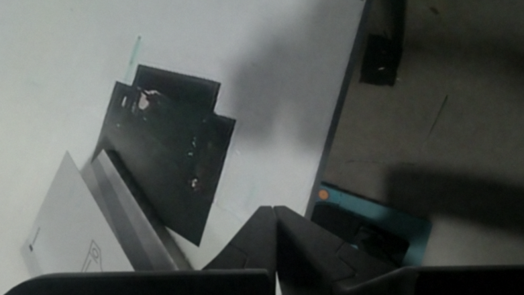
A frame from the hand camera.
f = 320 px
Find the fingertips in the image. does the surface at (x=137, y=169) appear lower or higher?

Higher.

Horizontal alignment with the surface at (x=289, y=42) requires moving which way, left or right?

Right.

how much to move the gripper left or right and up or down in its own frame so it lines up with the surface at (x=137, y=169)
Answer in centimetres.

11.1 cm left / 5.2 cm down.

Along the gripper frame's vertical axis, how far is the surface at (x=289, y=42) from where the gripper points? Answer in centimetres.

6.7 cm up.

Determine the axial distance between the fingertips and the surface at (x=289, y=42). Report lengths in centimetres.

Roughly 18.3 cm.

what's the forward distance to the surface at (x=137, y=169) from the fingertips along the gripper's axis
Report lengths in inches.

Roughly 8.2 in.

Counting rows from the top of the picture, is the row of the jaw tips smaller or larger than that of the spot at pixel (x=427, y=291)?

Smaller.

